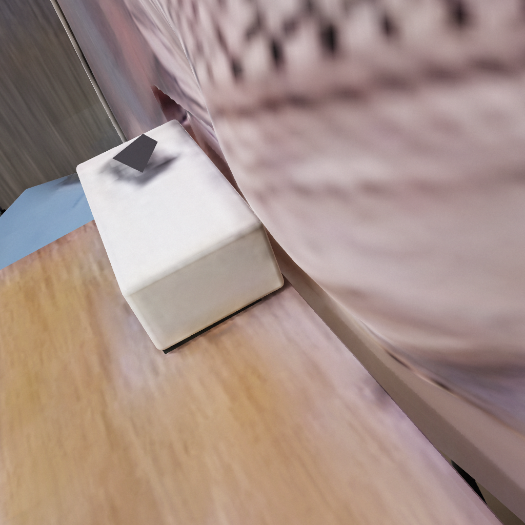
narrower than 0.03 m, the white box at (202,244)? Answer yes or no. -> No
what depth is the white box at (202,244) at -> Around 0.260 m
